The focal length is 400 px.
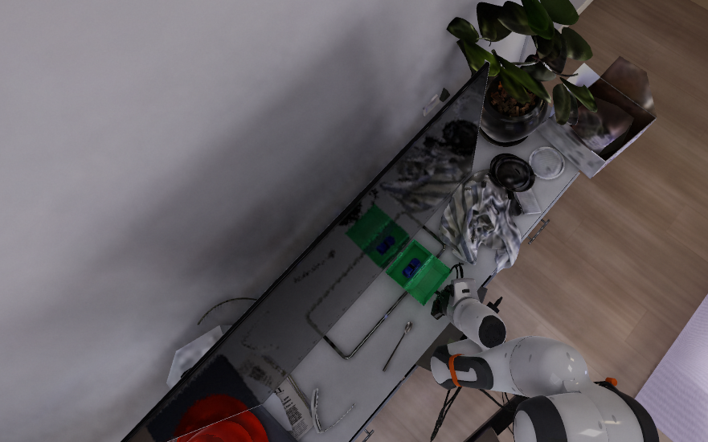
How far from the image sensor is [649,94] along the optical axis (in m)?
1.094

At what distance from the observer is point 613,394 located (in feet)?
1.953

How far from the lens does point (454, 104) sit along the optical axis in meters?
0.761

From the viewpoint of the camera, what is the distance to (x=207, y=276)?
1.187 m

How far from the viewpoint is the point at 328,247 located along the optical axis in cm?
78.6

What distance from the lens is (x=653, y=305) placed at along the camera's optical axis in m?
1.618

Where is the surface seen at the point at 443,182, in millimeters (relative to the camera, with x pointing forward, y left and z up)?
(1107, -259, 110)

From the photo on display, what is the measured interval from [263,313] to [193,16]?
0.494m

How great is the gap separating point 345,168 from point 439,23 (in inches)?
20.74

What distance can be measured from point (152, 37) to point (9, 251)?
1.302ft

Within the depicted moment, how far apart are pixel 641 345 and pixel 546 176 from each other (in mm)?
954

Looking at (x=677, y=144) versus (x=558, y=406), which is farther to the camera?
(x=677, y=144)

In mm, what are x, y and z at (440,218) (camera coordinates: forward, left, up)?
(1323, -300, 9)

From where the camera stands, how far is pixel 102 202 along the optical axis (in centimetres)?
76.4

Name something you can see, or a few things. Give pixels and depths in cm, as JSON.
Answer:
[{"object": "black disc", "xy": [514, 173], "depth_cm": 127.5}, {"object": "potted plant", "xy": [523, 109], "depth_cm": 116.0}, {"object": "green lunch box", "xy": [435, 267], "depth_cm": 124.8}]

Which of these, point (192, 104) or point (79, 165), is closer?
point (79, 165)

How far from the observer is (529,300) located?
174.1cm

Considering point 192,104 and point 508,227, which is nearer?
point 192,104
